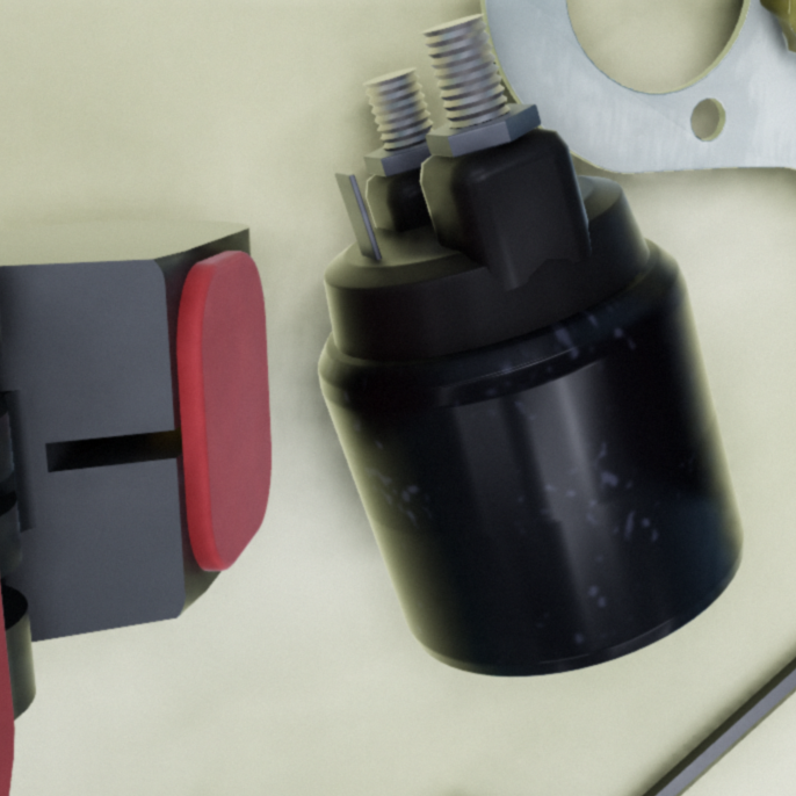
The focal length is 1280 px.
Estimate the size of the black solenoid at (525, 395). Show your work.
Physical size ~ 8.4 cm
Edge pixels: (406, 68), (620, 656)
Size in pixels = sqrt((620 - 406)**2 + (656 - 68)**2) = 626 px
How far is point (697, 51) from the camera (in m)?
0.20
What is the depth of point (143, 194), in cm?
18.0
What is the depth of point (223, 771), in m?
0.21
